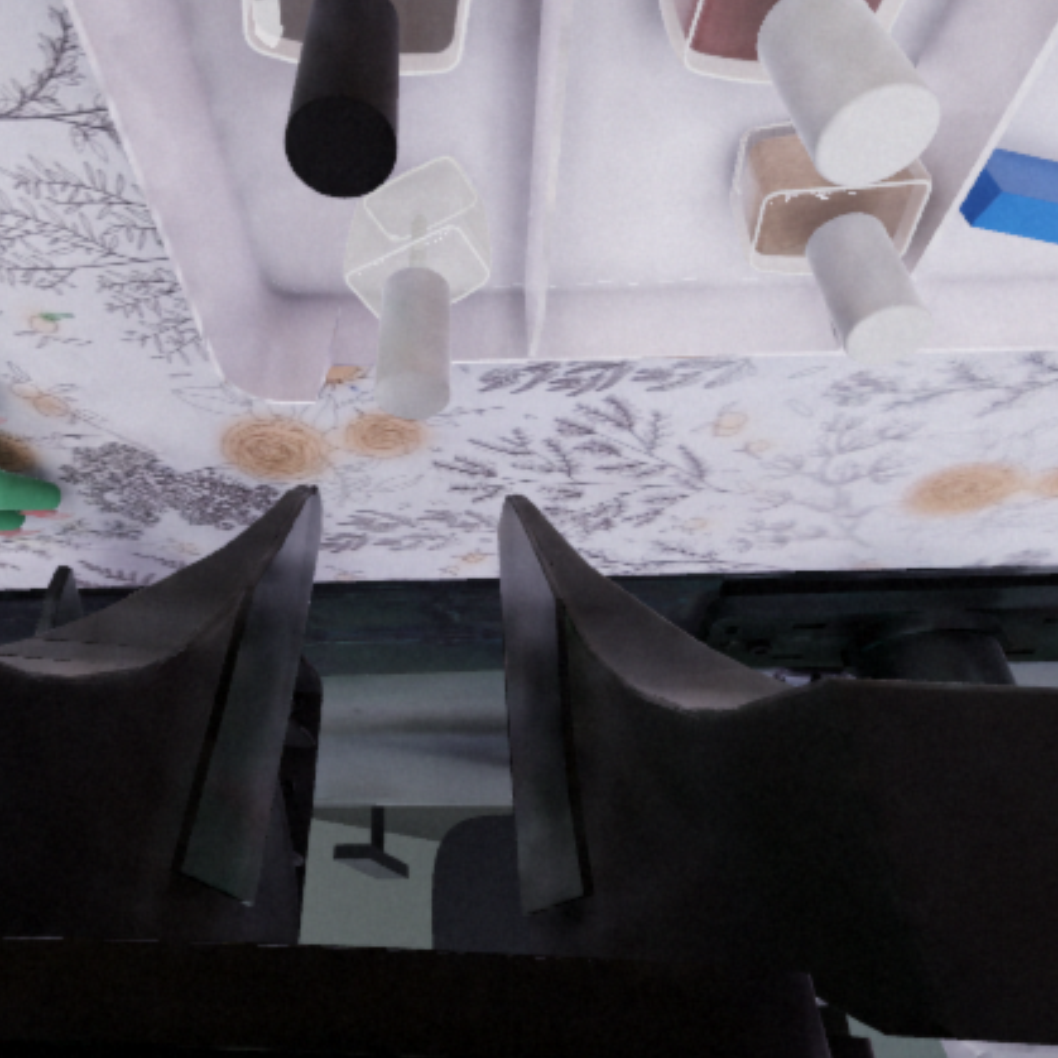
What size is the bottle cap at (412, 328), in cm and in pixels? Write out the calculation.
Real span: about 3.3 cm
Endpoints: (412, 268), (412, 419)
Span in pixels = 419 - 268 = 151 px
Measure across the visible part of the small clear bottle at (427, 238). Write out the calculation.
Real span: about 3.7 cm
Endpoints: (346, 279), (484, 210)
Span in pixels = sqrt((484 - 346)^2 + (279 - 210)^2) = 154 px
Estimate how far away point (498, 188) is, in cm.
18.9
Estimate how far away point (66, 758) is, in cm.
5.1
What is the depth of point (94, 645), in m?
0.072
